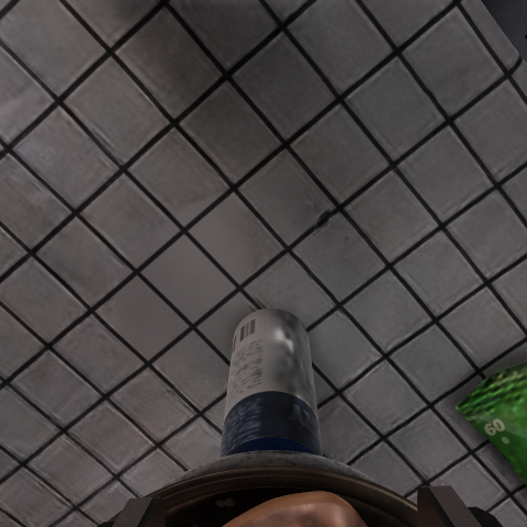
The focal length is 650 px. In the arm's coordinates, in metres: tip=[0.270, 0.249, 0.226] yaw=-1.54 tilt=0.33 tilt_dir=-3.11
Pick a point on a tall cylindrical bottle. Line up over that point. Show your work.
Tall cylindrical bottle: at (260, 391)
Where the gripper would land: (278, 221)
Gap right in the picture ≈ -0.011 m
Gap up in the picture ≈ -0.054 m
Picture right, in the arm's axes = (cos(yaw), sin(yaw)) = (cos(-1.54), sin(-1.54)) = (0.031, -1.000)
Picture up, in the arm's axes = (-sin(yaw), cos(yaw)) = (1.000, 0.031)
Move = gap right · picture right + gap up · picture up = -0.011 · (0.031, -1.000) + (-0.054) · (1.000, 0.031) = (-0.054, 0.009) m
New position = tip + move = (0.270, 0.249) + (-0.054, 0.009) = (0.216, 0.258) m
Length of the move = √((-0.054)² + 0.009²) = 0.055 m
Lined up before the move (within 0.02 m)? 0.055 ≥ 0.02, so no
